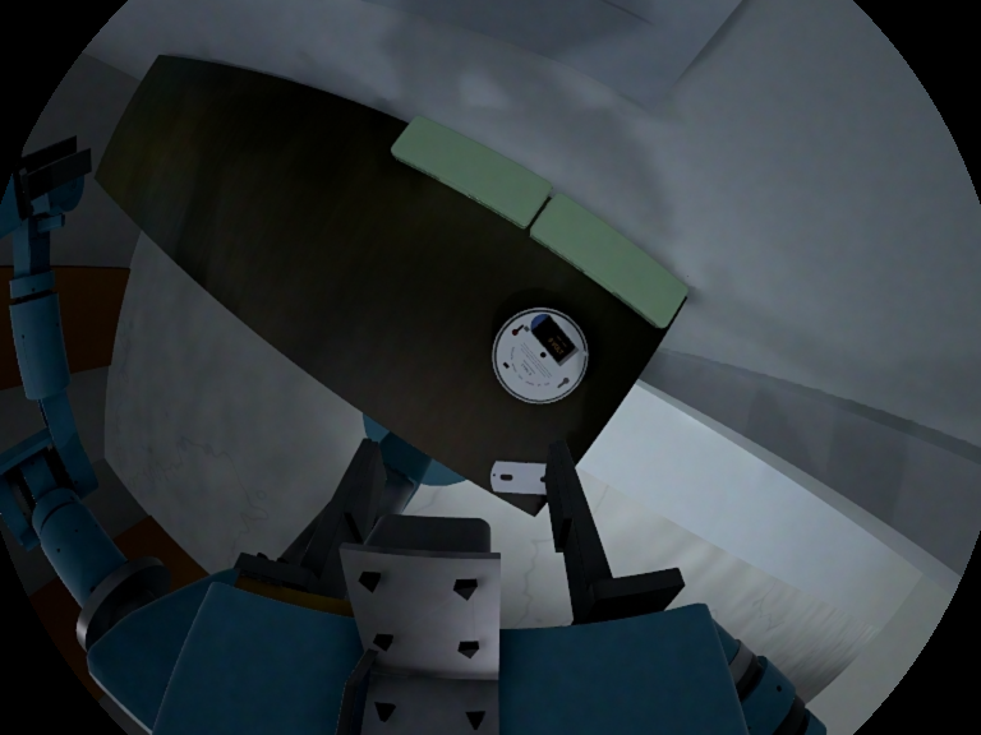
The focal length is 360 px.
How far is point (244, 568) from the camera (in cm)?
7.6
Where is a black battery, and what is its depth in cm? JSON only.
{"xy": [563, 346], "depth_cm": 36.7}
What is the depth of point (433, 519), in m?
0.07
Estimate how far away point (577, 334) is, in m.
0.36
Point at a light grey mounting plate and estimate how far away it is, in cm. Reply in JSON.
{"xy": [533, 482], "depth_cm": 42.5}
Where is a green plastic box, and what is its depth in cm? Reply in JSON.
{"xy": [454, 149], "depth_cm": 34.3}
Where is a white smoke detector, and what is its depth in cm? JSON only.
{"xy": [514, 355], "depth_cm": 37.0}
